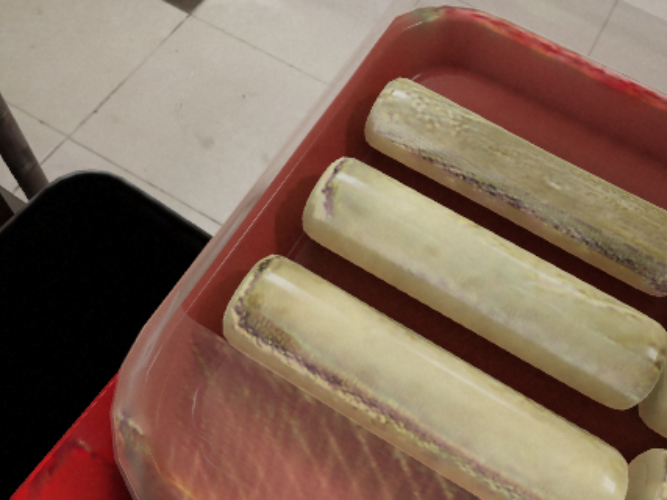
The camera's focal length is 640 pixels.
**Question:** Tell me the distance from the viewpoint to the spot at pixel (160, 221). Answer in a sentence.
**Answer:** The distance between the lens and the spot at pixel (160, 221) is 69.2 centimeters.

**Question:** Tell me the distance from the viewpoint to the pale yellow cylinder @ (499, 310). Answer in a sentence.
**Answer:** The distance between the lens and the pale yellow cylinder @ (499, 310) is 30.3 centimeters.

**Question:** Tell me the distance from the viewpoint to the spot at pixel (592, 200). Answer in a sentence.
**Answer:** The distance between the lens and the spot at pixel (592, 200) is 33.6 centimeters.

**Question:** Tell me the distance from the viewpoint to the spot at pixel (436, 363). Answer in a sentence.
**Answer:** The distance between the lens and the spot at pixel (436, 363) is 28.2 centimeters.

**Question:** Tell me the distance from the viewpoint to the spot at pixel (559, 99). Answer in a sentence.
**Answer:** The distance between the lens and the spot at pixel (559, 99) is 40.4 centimeters.

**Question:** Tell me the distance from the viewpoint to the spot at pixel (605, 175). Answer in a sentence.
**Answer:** The distance between the lens and the spot at pixel (605, 175) is 39.1 centimeters.

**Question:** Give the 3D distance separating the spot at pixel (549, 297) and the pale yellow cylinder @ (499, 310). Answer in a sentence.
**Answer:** A string stretched from the spot at pixel (549, 297) to the pale yellow cylinder @ (499, 310) would measure 2.4 centimeters.

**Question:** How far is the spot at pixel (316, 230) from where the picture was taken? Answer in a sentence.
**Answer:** The estimated depth of the spot at pixel (316, 230) from the camera is 32.5 centimeters.

